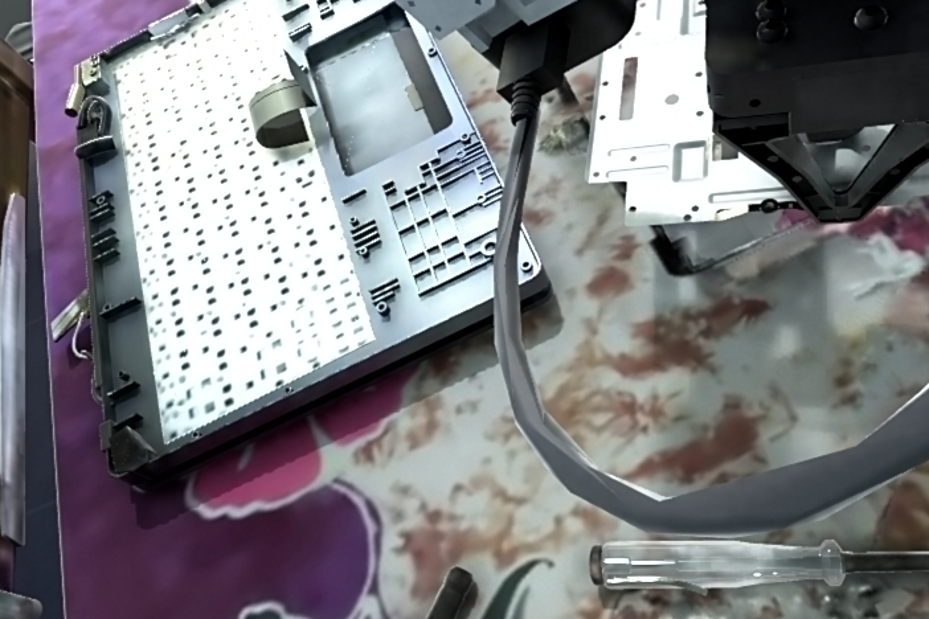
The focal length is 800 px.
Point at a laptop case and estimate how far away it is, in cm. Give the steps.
Position in the image: (262, 288)
Opposite edges: (87, 283), (464, 103)
Span in the image = sqrt((464 - 87)**2 + (283 - 103)**2) = 418 px
Actual span ~ 21.5 cm
Distance = focal length * actual span / span in the image = 800 * 21.5 / 418 = 41.1 cm
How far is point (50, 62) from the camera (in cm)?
56.1
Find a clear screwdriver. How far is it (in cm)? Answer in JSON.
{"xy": [809, 564], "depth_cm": 26.4}
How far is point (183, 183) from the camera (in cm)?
43.1
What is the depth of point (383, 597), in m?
0.315
